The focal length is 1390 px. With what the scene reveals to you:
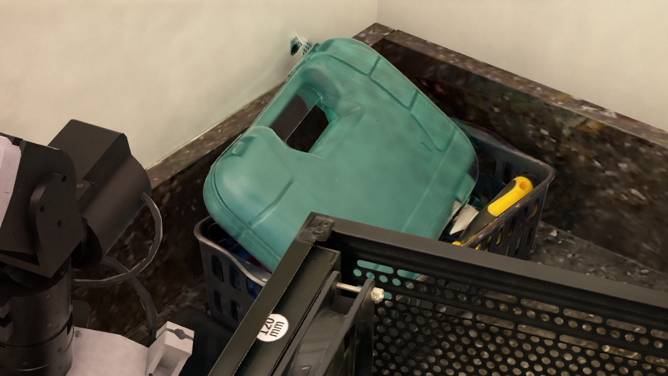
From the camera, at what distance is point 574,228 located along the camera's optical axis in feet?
3.85

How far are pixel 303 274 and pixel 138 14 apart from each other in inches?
10.12

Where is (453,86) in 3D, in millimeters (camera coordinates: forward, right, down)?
(1182, 102, -86)

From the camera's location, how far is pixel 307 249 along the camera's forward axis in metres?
0.82

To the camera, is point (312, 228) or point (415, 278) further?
point (415, 278)

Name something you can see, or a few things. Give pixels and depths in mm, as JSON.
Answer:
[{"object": "dark grey plastic basket", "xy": [515, 157], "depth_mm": 1134}, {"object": "teal tool case", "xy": [376, 172], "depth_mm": 1049}, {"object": "black pc case", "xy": [342, 250], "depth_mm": 859}]

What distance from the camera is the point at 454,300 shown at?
85.1 cm

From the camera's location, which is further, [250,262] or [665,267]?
[665,267]

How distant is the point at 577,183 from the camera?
1147 millimetres

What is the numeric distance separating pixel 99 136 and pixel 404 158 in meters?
0.32

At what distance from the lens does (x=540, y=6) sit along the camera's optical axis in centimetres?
111.4

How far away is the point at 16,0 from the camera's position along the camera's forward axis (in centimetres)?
86.6

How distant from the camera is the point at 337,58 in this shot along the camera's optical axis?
1101 mm

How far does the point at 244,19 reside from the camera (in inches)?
42.09

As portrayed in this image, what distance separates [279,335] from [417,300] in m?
0.25

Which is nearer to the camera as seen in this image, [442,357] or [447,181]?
[442,357]

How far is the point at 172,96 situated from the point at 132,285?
17.2 centimetres

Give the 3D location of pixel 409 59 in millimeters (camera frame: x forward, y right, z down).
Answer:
(1199, 65, -110)
